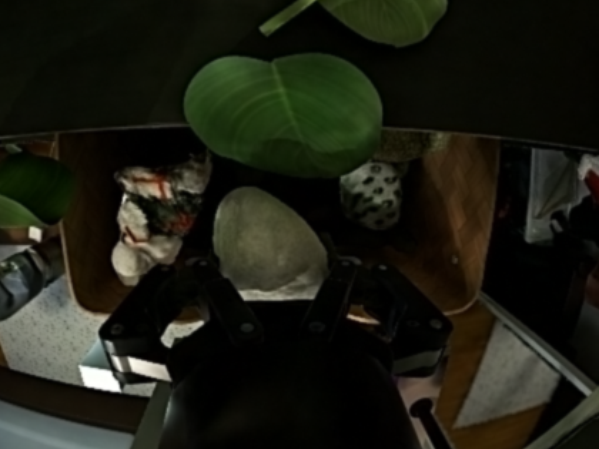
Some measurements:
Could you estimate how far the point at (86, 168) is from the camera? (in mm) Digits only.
232
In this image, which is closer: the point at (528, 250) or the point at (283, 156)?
point at (283, 156)
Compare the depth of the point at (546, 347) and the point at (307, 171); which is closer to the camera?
point at (307, 171)
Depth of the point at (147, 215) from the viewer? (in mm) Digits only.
241
